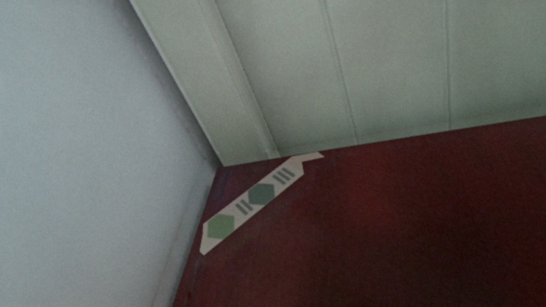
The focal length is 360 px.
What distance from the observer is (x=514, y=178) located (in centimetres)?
30.0

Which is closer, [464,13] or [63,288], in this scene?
[63,288]

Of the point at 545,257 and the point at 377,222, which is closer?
the point at 545,257

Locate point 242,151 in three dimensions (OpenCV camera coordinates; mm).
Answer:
(-39, -3, 464)

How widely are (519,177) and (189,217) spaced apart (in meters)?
0.333

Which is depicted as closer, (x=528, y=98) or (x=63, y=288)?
(x=63, y=288)

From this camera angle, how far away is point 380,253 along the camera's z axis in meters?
0.289

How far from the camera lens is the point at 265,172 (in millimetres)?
410

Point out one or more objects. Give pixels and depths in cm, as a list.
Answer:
- white strip [256,195]: 38.4 cm

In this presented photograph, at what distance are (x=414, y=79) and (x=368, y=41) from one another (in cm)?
6.6

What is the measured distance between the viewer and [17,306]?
21.9 centimetres

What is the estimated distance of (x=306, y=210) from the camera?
349 millimetres

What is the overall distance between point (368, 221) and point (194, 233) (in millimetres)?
213

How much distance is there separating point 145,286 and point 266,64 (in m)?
0.250

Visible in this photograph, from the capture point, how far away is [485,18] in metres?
0.326

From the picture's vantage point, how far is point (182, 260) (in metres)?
0.394

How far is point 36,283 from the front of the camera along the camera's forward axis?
0.233 meters

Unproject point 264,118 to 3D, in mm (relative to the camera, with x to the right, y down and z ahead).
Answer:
(-10, -42, 432)
